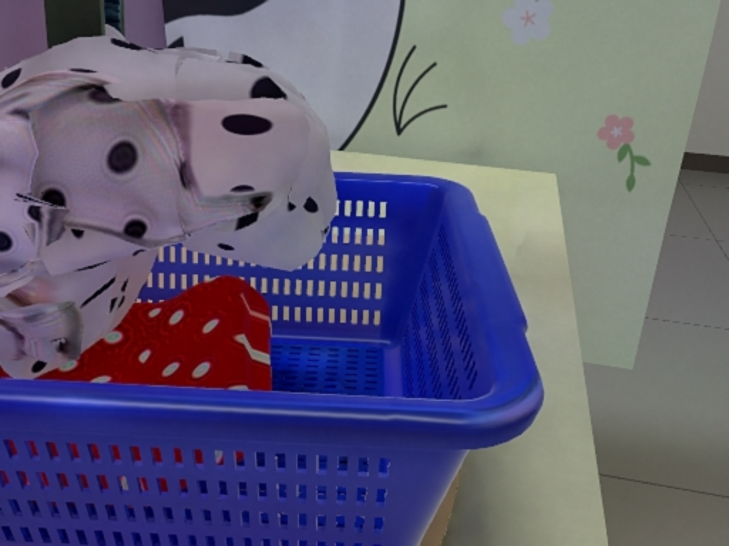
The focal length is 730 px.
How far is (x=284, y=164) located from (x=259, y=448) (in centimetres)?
11.9

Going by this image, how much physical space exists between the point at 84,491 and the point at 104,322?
89 millimetres

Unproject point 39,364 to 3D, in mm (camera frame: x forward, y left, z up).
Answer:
(362, 162, -46)

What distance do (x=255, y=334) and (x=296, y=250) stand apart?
7.1 centimetres

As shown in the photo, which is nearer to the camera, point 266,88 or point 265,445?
point 265,445

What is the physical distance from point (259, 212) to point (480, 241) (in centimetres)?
12.0

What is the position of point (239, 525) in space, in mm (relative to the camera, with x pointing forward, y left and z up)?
(286, 49, -99)

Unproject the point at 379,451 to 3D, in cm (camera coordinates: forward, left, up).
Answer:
(25.6, -0.5, -6.3)

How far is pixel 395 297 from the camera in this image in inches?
18.60

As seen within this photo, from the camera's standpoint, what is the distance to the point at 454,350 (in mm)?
325

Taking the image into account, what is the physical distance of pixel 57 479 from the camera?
271 mm

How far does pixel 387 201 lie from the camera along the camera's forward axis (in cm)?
46.0

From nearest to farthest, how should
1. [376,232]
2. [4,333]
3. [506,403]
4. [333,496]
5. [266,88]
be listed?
[506,403] < [333,496] < [266,88] < [4,333] < [376,232]

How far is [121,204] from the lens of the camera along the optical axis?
0.903 ft

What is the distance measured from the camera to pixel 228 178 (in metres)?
0.29

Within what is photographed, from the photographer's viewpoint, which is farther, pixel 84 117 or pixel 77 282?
pixel 77 282

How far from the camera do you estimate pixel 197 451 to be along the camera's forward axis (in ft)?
1.05

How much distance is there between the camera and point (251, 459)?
26.1 cm

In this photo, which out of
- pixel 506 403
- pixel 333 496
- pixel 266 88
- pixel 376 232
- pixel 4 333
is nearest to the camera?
pixel 506 403

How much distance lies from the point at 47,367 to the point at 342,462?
0.16m

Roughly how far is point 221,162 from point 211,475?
0.12m

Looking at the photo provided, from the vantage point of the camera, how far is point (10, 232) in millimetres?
273
